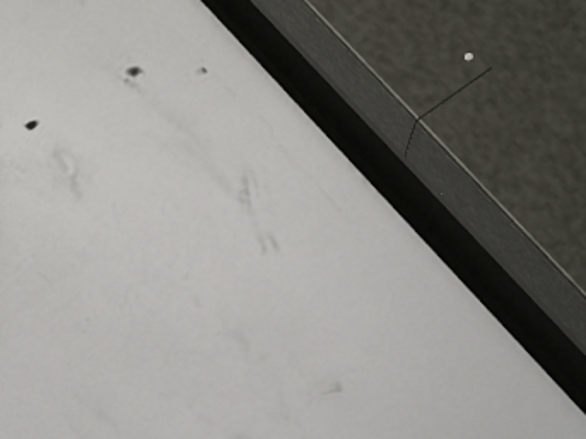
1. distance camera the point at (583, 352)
1.57 m.
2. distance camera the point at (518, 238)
1.50 m.
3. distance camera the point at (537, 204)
1.50 m.
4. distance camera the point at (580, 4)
1.56 m.
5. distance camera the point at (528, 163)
1.51 m.
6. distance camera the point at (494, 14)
1.55 m.
